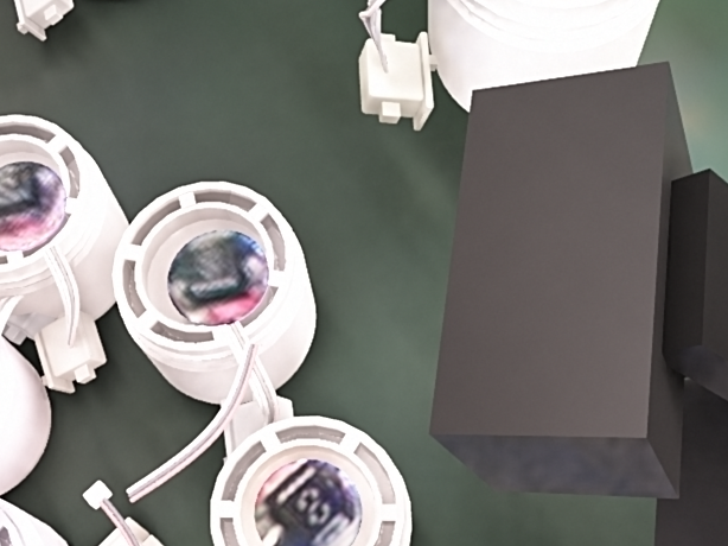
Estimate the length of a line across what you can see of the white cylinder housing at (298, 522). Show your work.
Physical size ~ 5.2 cm
Opposite edges: (211, 522), (411, 522)
Size in the image = 411 - 211 = 200 px
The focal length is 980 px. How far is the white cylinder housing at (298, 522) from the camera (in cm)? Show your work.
Depth = focal length * physical size / size in the image = 980 * 5.2 / 200 = 25.5 cm
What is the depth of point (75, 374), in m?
0.302
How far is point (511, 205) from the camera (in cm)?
10.7
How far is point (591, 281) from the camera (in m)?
0.100
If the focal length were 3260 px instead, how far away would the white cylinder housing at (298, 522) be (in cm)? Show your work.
Depth = focal length * physical size / size in the image = 3260 * 5.2 / 200 = 84.8 cm
